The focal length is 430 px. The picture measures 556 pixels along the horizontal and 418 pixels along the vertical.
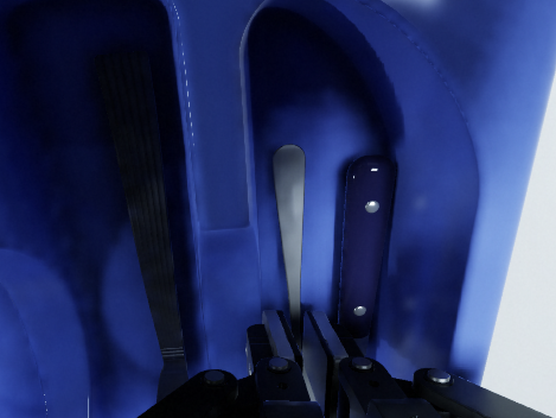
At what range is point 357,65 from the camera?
13.0 cm

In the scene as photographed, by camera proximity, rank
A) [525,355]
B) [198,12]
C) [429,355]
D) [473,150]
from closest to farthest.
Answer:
[198,12] → [473,150] → [429,355] → [525,355]

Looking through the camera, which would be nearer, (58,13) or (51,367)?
(58,13)

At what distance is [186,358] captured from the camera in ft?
0.562

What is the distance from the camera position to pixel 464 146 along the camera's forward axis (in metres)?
0.107

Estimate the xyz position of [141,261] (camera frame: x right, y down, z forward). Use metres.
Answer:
(-0.048, 0.018, 0.145)

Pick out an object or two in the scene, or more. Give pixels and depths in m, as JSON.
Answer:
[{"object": "silver spoon", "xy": [294, 175], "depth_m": 0.142}]

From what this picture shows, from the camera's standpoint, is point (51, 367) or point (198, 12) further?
point (51, 367)

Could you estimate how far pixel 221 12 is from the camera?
84mm

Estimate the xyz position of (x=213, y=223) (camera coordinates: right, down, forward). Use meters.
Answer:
(-0.016, 0.004, 0.103)

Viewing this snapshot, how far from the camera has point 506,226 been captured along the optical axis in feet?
0.367

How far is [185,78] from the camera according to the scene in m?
0.089

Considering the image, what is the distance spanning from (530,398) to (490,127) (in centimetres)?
15.9

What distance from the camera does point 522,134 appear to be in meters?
0.103

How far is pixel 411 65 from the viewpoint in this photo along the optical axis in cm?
10.3

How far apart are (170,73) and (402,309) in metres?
0.107

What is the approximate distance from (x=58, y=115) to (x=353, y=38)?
0.089 meters
